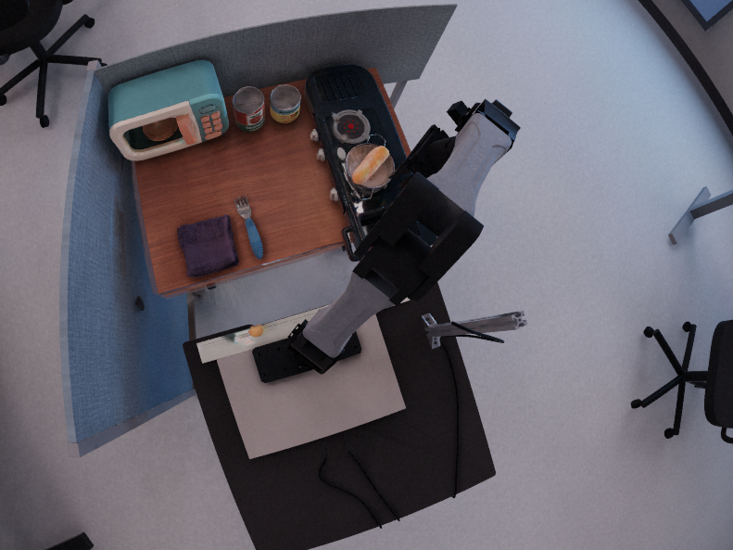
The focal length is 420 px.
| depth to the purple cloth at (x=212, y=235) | 76.7 centimetres |
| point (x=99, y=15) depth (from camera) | 152.2 centimetres |
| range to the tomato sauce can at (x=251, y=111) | 76.3 centimetres |
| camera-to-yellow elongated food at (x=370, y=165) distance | 76.5 centimetres |
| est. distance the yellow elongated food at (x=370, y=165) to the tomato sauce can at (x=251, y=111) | 26.3 centimetres |
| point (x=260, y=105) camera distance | 76.9 centimetres |
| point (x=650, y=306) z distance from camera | 183.7 centimetres |
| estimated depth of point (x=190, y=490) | 131.0 centimetres |
